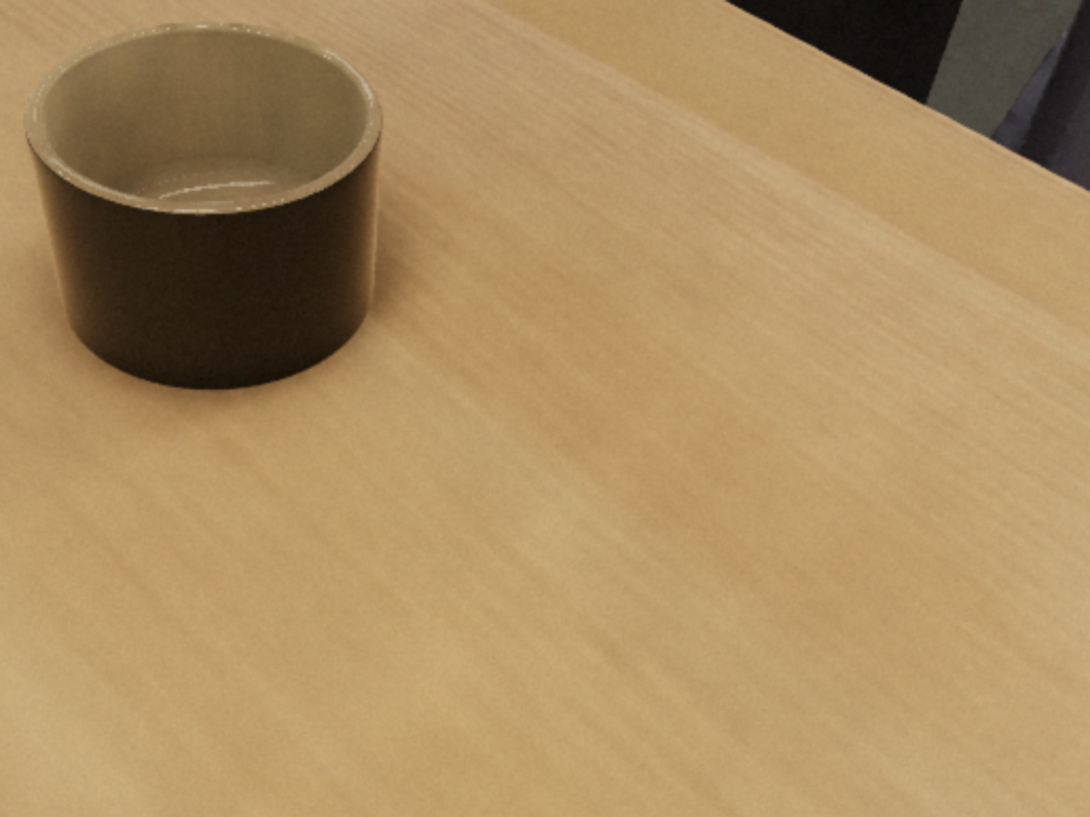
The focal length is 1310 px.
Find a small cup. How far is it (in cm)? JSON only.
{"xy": [246, 240], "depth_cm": 20.1}
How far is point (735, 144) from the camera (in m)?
0.298
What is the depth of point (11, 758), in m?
0.171
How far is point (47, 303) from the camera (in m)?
0.233
